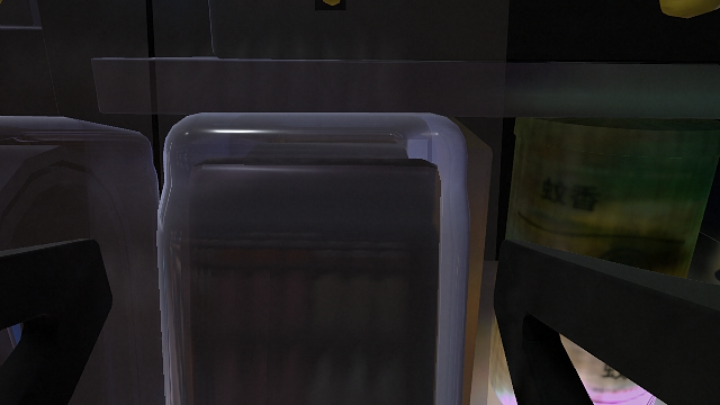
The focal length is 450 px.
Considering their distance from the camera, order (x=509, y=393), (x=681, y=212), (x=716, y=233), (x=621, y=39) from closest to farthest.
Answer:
(x=621, y=39), (x=681, y=212), (x=509, y=393), (x=716, y=233)

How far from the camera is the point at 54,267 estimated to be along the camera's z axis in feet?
0.230

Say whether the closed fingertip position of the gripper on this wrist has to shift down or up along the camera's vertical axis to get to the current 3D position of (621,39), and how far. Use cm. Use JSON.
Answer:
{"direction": "up", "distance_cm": 9.4}

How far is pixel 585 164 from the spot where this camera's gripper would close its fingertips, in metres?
0.231

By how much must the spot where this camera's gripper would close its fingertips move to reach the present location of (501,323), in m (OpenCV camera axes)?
(0.036, 0.009, -0.003)

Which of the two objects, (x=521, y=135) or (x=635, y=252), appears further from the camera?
(x=521, y=135)

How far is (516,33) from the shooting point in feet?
0.746

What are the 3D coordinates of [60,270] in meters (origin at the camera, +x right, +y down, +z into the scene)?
(-0.047, 0.011, 0.071)

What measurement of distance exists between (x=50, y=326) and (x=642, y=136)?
0.894 ft

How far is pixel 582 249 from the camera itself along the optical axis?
0.908ft

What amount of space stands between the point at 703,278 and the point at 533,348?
1789 millimetres

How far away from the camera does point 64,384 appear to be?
7.2cm

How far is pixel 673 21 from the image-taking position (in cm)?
22.5

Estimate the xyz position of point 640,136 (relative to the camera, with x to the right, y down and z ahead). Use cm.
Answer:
(15.2, -3.6, 24.6)

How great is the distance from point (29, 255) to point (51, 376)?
0.064 ft

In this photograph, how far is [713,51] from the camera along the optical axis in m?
0.229

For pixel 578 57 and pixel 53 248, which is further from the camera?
pixel 578 57

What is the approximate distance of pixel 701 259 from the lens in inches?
58.36

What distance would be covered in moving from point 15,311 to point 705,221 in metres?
1.824

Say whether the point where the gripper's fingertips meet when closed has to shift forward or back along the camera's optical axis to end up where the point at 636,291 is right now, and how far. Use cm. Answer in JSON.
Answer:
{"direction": "back", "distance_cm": 4.1}

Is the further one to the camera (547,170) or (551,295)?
(547,170)

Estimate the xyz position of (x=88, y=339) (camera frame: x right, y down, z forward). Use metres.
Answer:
(-0.047, 0.024, 0.079)

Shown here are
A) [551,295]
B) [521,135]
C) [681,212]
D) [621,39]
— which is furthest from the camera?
[521,135]

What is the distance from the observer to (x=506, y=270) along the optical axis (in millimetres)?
78

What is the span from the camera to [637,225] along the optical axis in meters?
0.262
